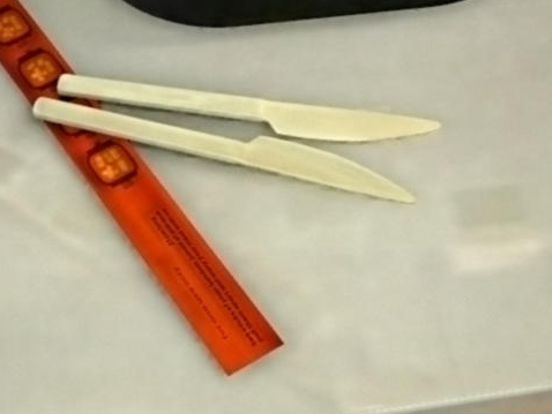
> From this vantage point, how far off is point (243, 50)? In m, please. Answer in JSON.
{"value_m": 0.506}
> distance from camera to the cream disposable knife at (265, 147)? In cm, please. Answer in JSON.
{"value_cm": 47.3}
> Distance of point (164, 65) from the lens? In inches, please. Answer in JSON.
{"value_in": 19.6}
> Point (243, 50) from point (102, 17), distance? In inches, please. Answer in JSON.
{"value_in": 2.4}
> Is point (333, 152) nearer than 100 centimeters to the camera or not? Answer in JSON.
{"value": true}
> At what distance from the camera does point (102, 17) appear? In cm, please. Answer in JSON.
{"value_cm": 51.0}
